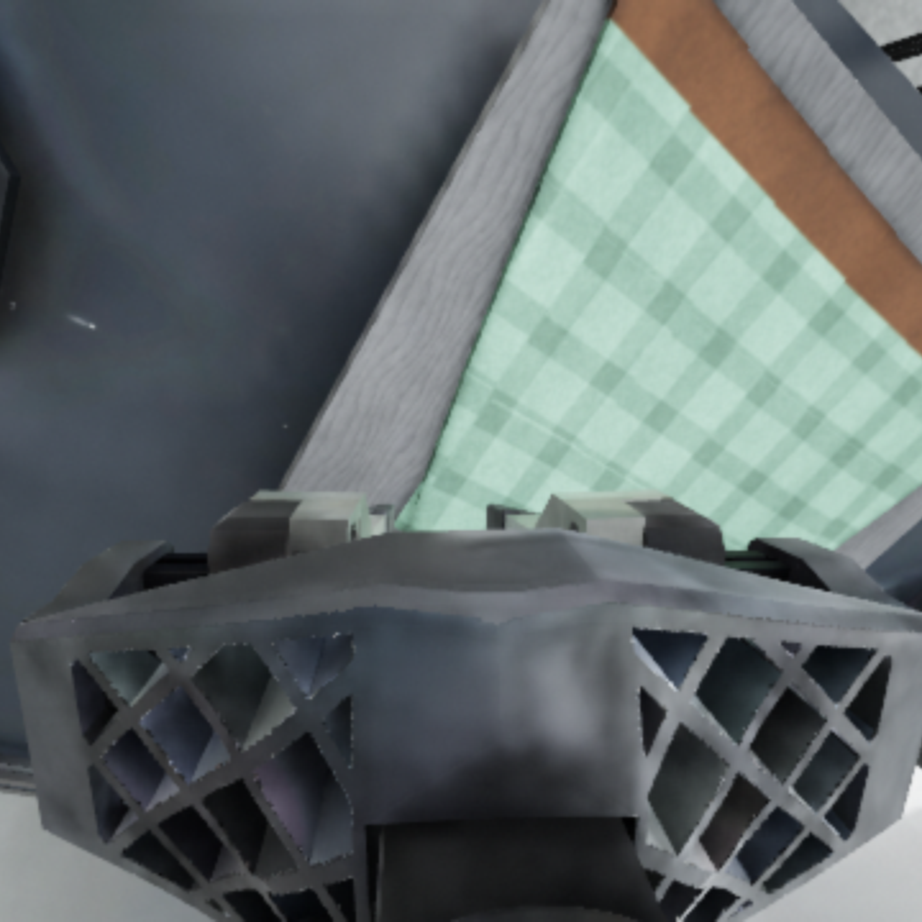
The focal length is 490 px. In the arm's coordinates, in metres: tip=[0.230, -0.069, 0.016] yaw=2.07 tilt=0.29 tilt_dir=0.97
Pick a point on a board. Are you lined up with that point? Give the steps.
Board: at (428, 300)
Where the gripper would land: (416, 447)
Offset right in the image: about 0.005 m
Offset up in the image: about 0.072 m
Image right, in the arm's axes = (cos(yaw), sin(yaw)) = (cos(2.07), sin(2.07)) = (-0.479, 0.878)
Image up, in the arm's axes = (-sin(yaw), cos(yaw)) = (-0.878, -0.479)
Move = offset right * image right + offset up * image up = 0.005 * (-0.479, 0.878) + 0.072 * (-0.878, -0.479) = (-0.066, -0.030) m
Goal = tip + move = (0.230, -0.069) + (-0.066, -0.030) = (0.164, -0.099) m
Distance to move = sqrt((-0.066)^2 + (-0.030)^2) = 0.072 m
Lined up (within 0.02 m)? 0.072 >= 0.02, so no
